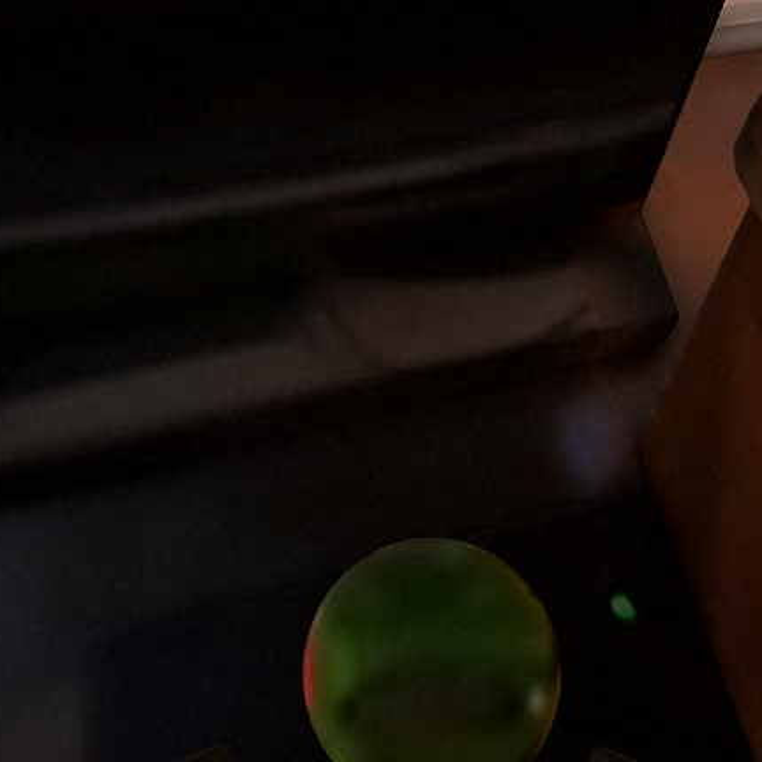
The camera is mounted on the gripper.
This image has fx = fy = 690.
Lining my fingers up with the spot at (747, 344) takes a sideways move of 9 centimeters to the right.
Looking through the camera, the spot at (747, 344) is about 19 centimeters away.
